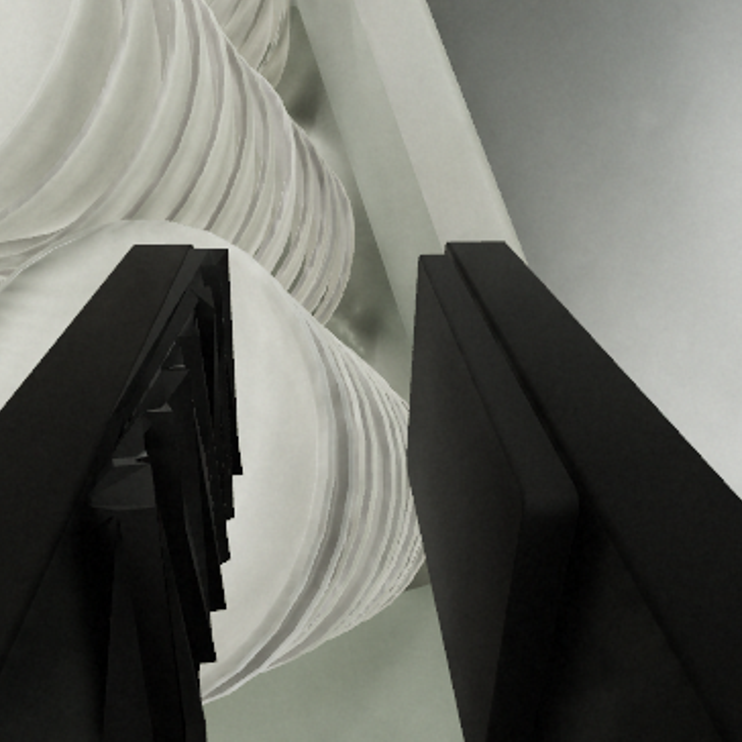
How far does the camera sit from the surface at x=145, y=115?
Answer: 5.3 in
in my own camera frame should I move up or down so I'm pointing straight at the surface at x=145, y=115
Answer: Up
How much do the fingers need to go left or right to get in line with the surface at x=145, y=115?
Answer: 1.2 in to the left
